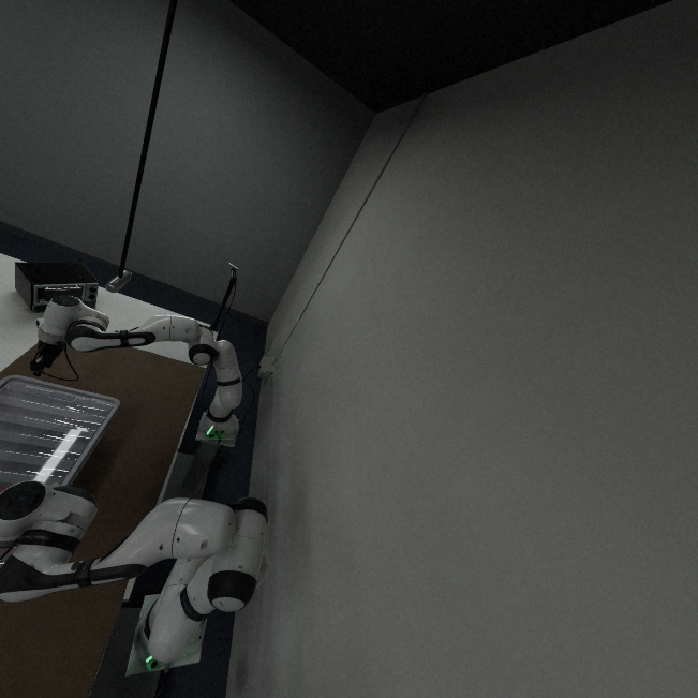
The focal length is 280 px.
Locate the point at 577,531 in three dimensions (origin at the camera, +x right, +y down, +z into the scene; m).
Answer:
(0.378, 0.301, 0.532)

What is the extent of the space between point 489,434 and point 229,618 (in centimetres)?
182.5

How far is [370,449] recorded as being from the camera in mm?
1059

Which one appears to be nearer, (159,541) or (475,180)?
(159,541)

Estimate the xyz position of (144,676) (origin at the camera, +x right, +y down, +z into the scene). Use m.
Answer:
(-0.816, 1.268, 1.133)

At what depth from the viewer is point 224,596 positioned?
0.596m

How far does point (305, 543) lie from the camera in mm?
1235

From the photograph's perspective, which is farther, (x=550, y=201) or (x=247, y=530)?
(x=550, y=201)

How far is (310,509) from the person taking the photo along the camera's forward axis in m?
1.283

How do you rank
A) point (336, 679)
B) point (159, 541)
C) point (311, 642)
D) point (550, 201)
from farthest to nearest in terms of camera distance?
point (311, 642) → point (336, 679) → point (550, 201) → point (159, 541)

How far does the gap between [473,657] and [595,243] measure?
0.870 m

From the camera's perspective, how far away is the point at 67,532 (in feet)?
1.849

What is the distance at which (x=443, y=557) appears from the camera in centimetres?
71.4

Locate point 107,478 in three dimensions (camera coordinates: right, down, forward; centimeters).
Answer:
(-97.8, 51.1, 107.4)

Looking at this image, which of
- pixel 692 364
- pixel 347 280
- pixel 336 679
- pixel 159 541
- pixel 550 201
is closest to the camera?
pixel 692 364

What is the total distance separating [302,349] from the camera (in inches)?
83.63

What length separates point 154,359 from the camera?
157.1 cm

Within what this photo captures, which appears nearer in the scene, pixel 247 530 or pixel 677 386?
pixel 677 386

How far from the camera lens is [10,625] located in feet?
2.440

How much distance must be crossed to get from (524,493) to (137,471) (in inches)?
54.47

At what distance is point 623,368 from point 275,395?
2.178 m

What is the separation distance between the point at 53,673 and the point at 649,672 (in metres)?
1.291

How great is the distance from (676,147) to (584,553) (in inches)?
30.13
